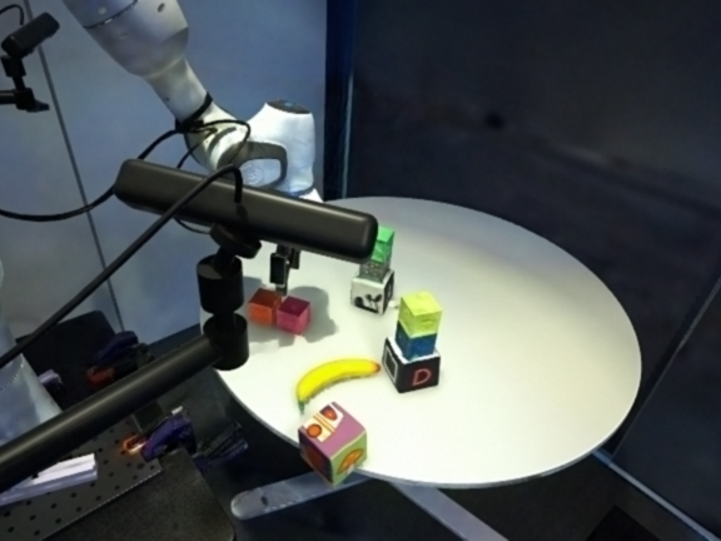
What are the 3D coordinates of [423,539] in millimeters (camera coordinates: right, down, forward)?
(184, 787, 1404)

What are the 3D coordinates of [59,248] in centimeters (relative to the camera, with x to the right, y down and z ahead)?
(-98.9, -7.2, 151.4)

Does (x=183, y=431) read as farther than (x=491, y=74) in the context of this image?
No

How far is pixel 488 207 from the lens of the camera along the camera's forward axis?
1.681 m

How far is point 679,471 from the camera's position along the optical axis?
1453mm

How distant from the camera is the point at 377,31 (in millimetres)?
1786

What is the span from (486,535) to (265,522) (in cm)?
64.7

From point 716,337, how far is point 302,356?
41.77 inches

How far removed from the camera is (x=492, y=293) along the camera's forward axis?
46.10 inches

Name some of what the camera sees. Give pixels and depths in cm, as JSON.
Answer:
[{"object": "blue block", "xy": [421, 343], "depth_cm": 84.8}, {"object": "yellow banana", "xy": [313, 385], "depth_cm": 85.7}, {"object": "soft block", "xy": [333, 440], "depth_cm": 70.9}, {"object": "lime green block", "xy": [412, 307], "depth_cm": 81.8}, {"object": "magenta block", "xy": [298, 316], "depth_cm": 96.9}]

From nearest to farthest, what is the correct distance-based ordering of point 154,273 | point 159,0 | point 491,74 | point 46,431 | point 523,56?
point 46,431 < point 159,0 < point 523,56 < point 491,74 < point 154,273

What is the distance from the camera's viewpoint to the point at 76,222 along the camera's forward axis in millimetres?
1513

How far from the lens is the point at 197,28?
4.876 ft

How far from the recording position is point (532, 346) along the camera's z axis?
1027 mm

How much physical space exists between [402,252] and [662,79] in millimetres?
745

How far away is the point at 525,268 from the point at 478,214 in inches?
11.64

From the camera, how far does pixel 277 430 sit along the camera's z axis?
807mm

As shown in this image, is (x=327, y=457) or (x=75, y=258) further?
(x=75, y=258)
